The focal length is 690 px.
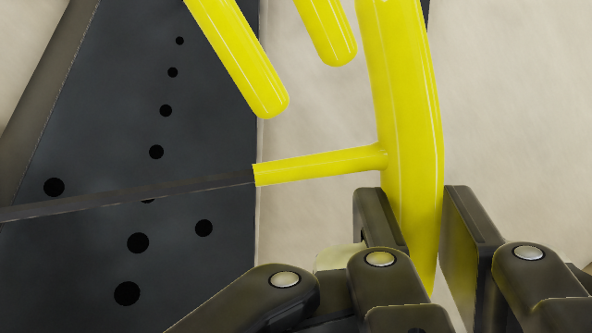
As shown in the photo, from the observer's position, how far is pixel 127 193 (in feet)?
0.502

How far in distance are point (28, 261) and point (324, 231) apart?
0.155 m

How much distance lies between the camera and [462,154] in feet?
1.267

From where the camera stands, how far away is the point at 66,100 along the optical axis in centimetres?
27.4

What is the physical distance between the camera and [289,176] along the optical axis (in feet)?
0.512

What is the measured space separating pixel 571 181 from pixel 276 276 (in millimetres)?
348

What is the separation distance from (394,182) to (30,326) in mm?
195

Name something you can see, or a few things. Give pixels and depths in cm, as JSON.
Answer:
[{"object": "small yellow wrench", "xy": [414, 94], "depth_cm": 15.0}]

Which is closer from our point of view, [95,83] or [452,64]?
[95,83]

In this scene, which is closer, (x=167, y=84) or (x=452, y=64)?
(x=167, y=84)

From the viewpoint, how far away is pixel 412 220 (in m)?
0.160

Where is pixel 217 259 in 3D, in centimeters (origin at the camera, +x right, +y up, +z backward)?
(-3.5, -4.2, -31.2)

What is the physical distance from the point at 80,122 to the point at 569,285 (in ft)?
0.703

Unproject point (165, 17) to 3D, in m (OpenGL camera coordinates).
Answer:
(-0.054, 0.061, -0.283)

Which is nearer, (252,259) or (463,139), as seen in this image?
(252,259)

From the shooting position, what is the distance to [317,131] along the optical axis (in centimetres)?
35.0

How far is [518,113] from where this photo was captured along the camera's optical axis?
389 millimetres

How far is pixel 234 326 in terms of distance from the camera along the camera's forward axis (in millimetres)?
104
